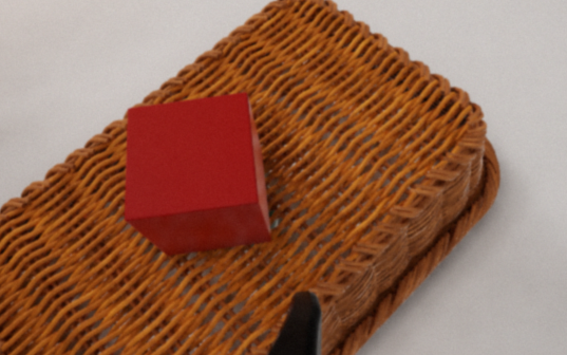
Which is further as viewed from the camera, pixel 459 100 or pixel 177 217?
pixel 459 100

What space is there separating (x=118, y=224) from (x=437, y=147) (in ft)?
0.51

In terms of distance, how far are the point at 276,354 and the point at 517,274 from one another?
212 millimetres

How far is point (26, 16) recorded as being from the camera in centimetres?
36.7

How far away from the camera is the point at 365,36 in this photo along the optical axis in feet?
0.78

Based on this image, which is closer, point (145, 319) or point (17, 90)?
point (145, 319)

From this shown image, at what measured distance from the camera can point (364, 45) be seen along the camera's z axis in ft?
0.77

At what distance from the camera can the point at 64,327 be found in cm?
18.3

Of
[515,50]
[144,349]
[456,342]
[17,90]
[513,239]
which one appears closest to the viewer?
[144,349]

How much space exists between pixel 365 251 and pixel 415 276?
0.06m

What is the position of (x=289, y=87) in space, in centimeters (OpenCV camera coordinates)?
(0.4, -4.7, 23.0)

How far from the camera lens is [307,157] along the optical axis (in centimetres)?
20.8

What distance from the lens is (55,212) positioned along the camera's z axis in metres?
0.21

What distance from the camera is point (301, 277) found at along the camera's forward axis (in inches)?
7.33

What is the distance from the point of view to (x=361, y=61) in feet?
0.76

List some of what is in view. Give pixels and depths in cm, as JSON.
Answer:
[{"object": "red cube", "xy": [181, 147], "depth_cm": 16.2}, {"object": "brown wicker basket", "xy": [348, 309], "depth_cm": 20.4}]

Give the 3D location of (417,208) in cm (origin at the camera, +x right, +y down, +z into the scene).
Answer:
(6.0, 1.4, 19.3)

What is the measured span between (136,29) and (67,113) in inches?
3.43
